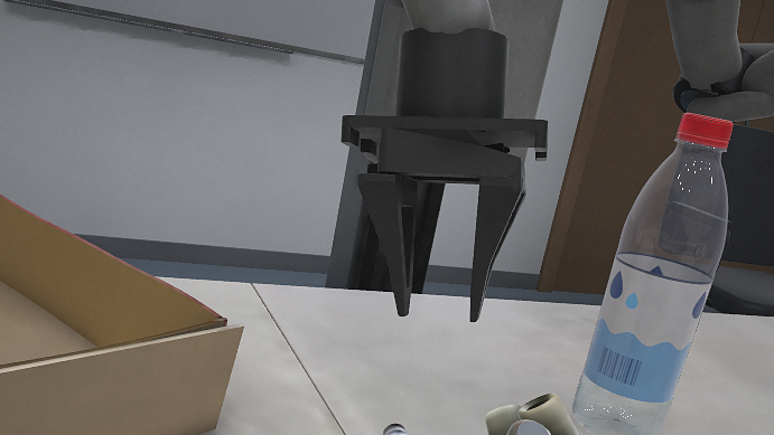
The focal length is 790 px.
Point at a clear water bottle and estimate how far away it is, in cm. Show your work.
Pixel: (653, 320)
Endpoints: (609, 276), (703, 307)
Span in the image = √((703 - 609)² + (307 - 276)²) = 99 px
True span ≈ 6.3 cm
Depth = focal length · true span / span in the image = 790 · 6.3 / 99 = 50.3 cm
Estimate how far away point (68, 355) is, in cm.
36.4
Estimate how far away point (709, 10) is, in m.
0.825
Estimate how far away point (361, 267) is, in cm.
95.2
